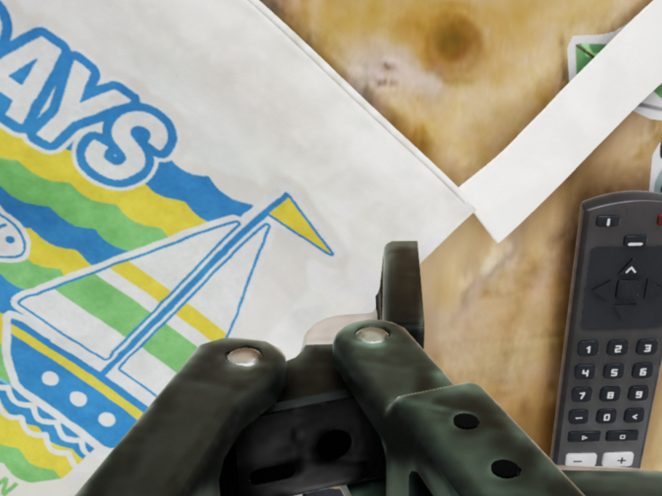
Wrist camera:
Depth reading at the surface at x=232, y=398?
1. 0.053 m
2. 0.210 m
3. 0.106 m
3.
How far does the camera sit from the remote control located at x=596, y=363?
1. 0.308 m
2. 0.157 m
1.
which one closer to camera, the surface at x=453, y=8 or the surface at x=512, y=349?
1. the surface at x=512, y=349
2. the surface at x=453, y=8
2.
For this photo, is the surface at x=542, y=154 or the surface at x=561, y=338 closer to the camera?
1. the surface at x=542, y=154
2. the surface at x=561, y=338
1.
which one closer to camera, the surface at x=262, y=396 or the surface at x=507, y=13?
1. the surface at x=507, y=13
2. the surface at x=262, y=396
2.
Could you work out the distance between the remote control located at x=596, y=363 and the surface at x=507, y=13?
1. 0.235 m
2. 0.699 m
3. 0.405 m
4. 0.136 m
4.
